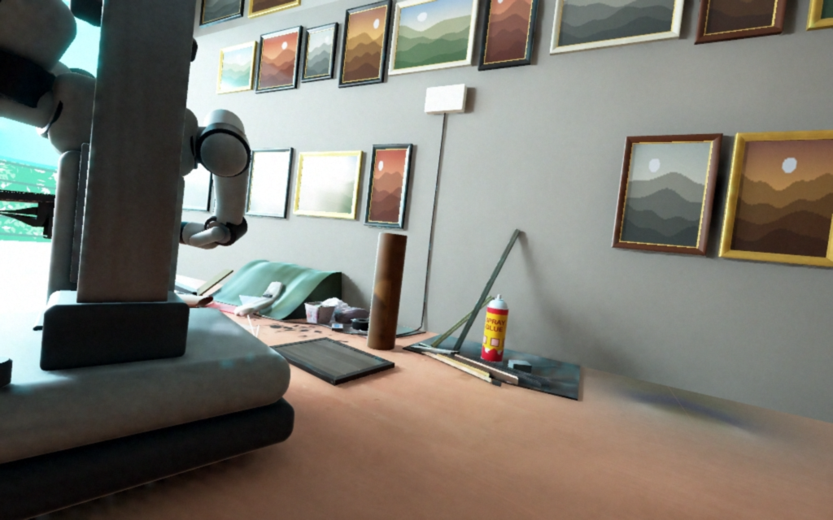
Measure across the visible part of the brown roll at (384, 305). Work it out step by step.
Actual size ≈ 44.6 cm
Opposite edges: (379, 350), (393, 234)
Apparent size = sqrt((393 - 379)^2 + (350 - 234)^2) = 117 px
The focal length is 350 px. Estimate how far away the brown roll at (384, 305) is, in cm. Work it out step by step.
Depth = focal length * actual size / apparent size = 350 * 44.6 / 117 = 133.4 cm
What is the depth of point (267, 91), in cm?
227.8
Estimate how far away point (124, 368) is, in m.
0.485
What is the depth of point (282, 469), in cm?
60.1
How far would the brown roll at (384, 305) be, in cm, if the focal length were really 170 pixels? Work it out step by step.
Depth = focal length * actual size / apparent size = 170 * 44.6 / 117 = 64.8 cm
